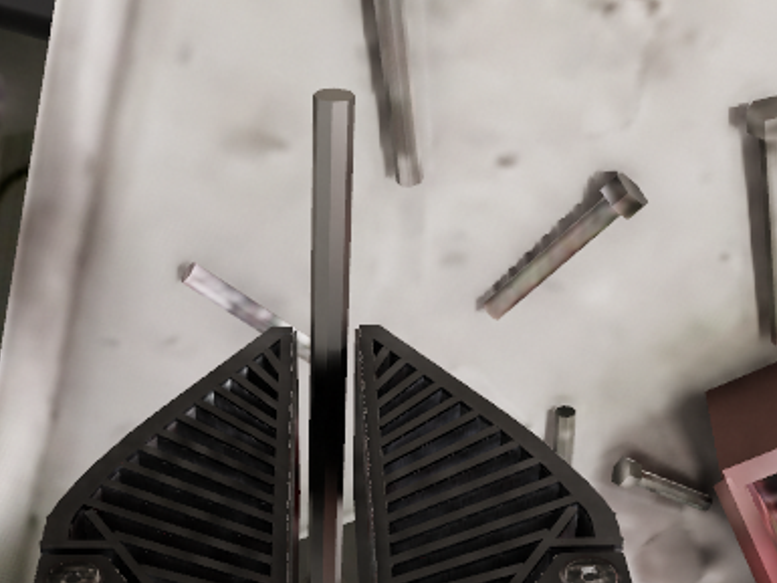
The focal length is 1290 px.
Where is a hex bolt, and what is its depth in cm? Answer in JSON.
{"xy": [521, 285], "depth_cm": 24.4}
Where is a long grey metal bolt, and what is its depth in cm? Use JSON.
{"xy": [338, 126], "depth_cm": 14.3}
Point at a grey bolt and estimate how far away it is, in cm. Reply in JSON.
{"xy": [402, 140], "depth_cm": 22.6}
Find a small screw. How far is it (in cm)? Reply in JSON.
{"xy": [630, 471], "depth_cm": 27.2}
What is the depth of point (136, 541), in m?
0.128
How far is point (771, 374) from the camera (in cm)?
25.8
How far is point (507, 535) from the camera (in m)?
0.130
